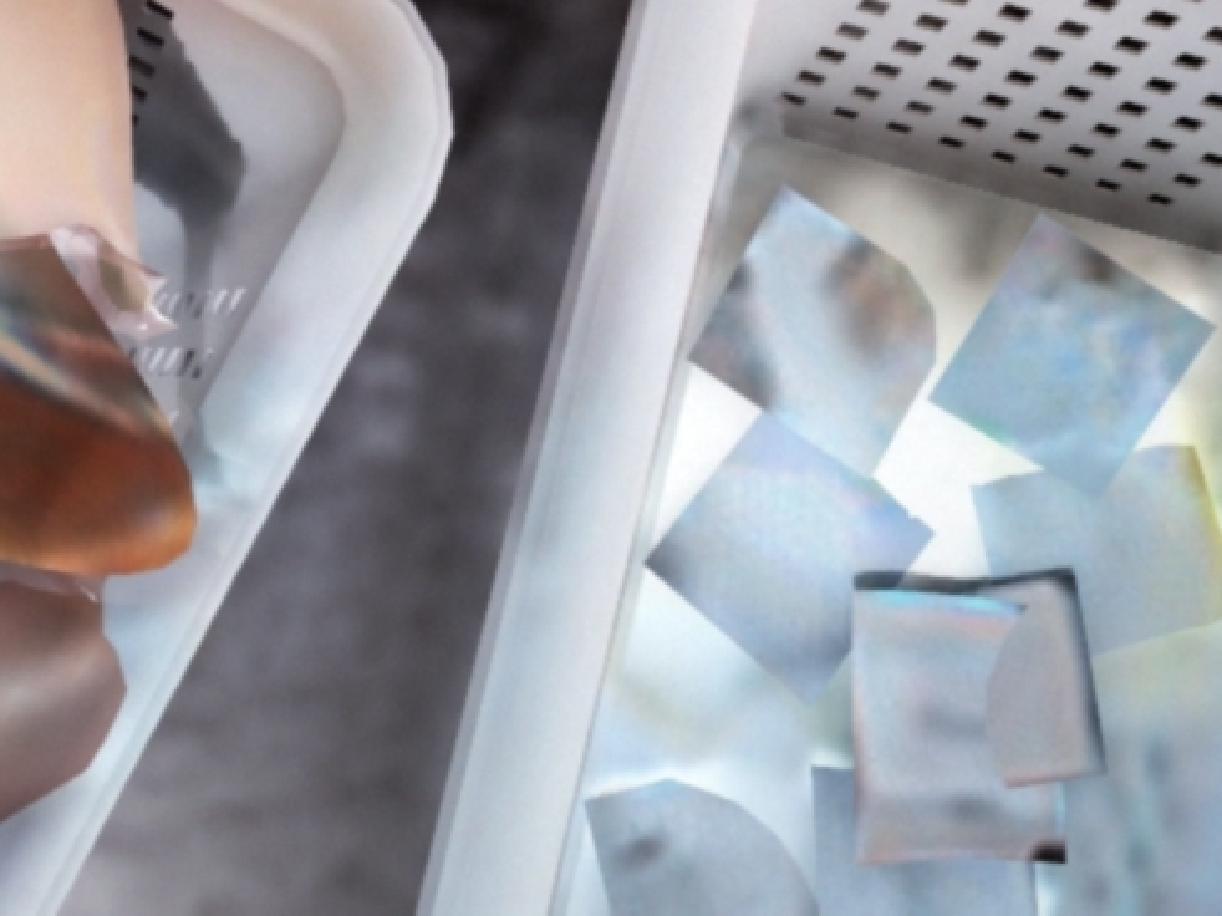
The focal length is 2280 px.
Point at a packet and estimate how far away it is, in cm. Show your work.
Pixel: (1029, 715)
Edge pixels: (1011, 582), (1044, 783)
Apparent span = sqrt((1044 - 1011)^2 + (783 - 582)^2) = 204 px
Physical span ≈ 4.4 cm
Distance = focal length * physical span / apparent span = 2280 * 4.4 / 204 = 49.2 cm
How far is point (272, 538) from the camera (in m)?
0.499
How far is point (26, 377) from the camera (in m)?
0.360
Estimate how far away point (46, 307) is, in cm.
37.6
